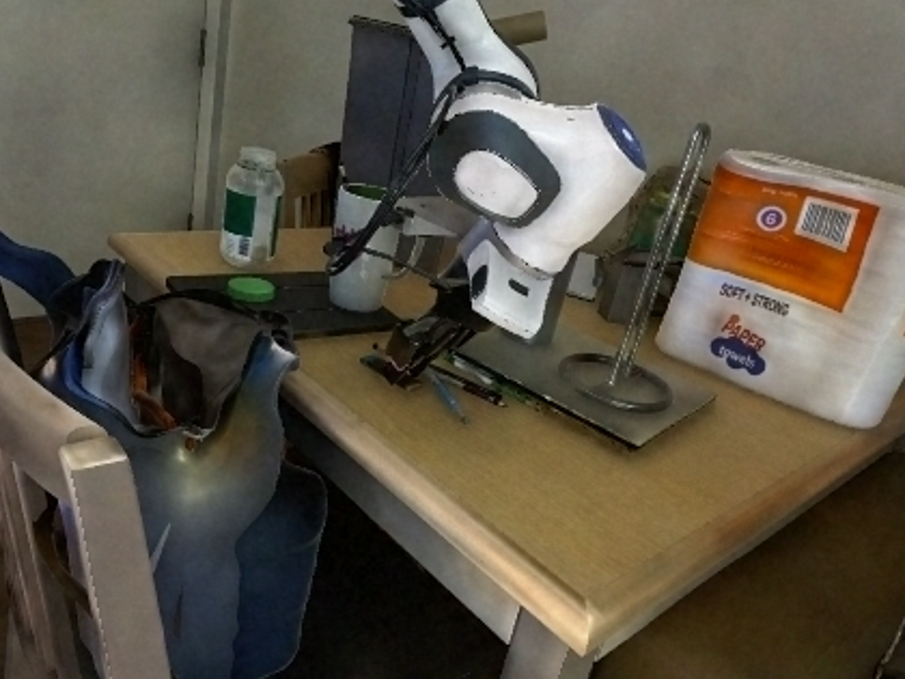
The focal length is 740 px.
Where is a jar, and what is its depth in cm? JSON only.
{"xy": [261, 199], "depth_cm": 102.0}
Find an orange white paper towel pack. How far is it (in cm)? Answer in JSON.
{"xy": [785, 317], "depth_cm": 96.8}
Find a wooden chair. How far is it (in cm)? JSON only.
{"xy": [85, 464], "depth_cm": 43.2}
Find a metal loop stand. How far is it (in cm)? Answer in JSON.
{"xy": [669, 399], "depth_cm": 84.8}
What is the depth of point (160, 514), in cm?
60.6
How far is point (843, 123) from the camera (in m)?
1.17
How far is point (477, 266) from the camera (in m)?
0.66
